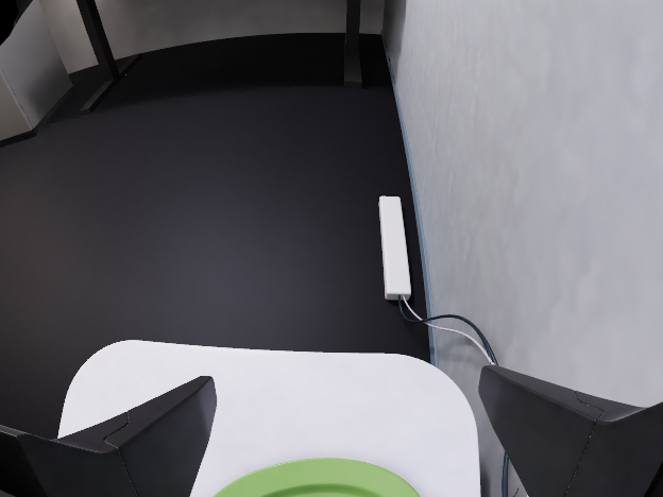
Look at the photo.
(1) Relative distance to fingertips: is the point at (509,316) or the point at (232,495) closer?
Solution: point at (232,495)
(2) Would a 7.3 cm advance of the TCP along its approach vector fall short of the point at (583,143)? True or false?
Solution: true
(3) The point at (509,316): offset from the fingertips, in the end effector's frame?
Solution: right by 21.9 cm, down by 7.2 cm and forward by 26.4 cm
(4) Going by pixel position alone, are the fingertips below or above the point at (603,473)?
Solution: above
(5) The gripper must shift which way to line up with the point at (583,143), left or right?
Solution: right
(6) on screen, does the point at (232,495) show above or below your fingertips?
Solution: below
